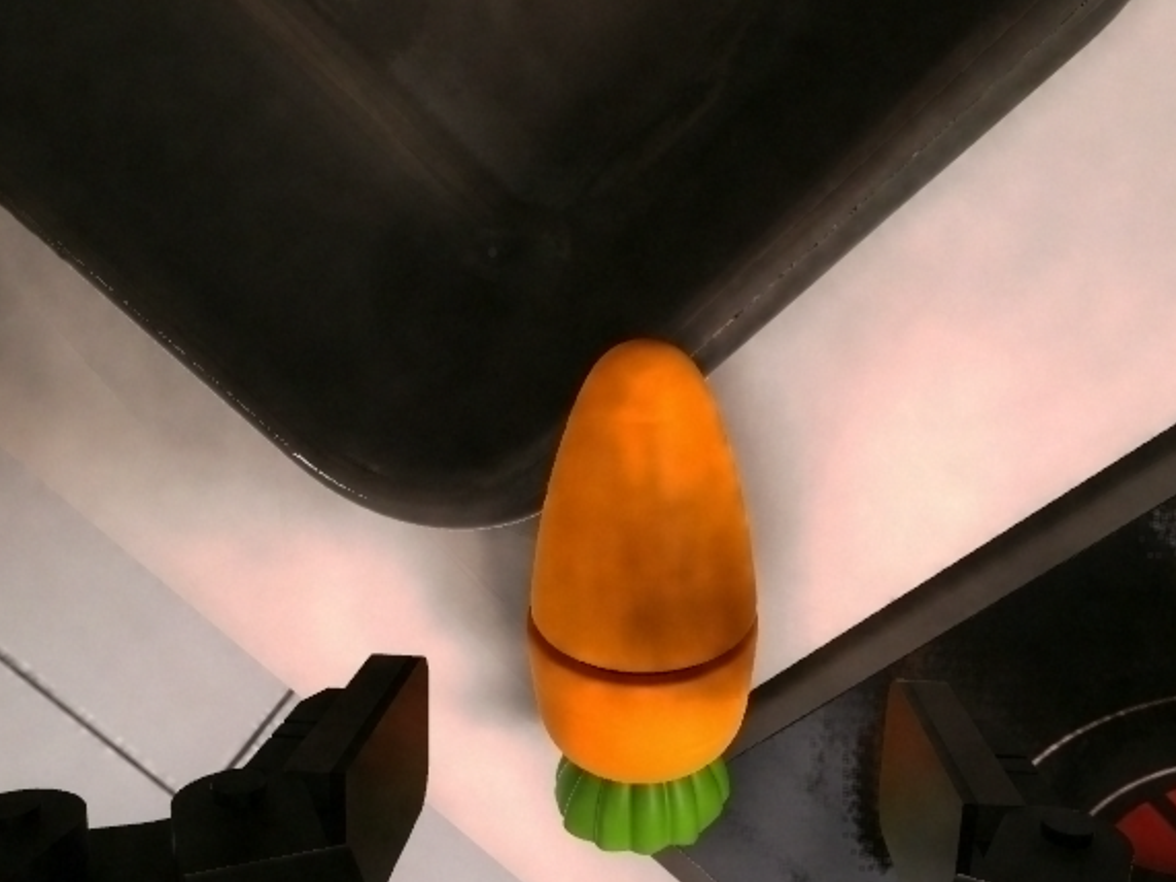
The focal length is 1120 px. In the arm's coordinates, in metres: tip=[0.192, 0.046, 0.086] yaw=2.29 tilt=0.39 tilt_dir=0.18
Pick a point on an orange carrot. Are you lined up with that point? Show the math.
Orange carrot: at (612, 495)
Going straight down, the gripper lands at: (686, 653)
Offset right in the picture: about -0.012 m
Offset up in the picture: about 0.024 m
Picture right, in the arm's axes = (cos(yaw), sin(yaw)) = (cos(2.29), sin(2.29)) = (-0.659, 0.752)
Picture up, in the arm's axes = (-sin(yaw), cos(yaw)) = (-0.752, -0.659)
Move = offset right * picture right + offset up * picture up = -0.012 * (-0.659, 0.752) + 0.024 * (-0.752, -0.659) = (-0.010, -0.025) m
Target = tip + move = (0.192, 0.046) + (-0.010, -0.025) = (0.182, 0.021) m
Distance to move = sqrt((-0.010)^2 + (-0.025)^2) = 0.027 m
Lined up (within 0.02 m)? 0.027 >= 0.02, so no
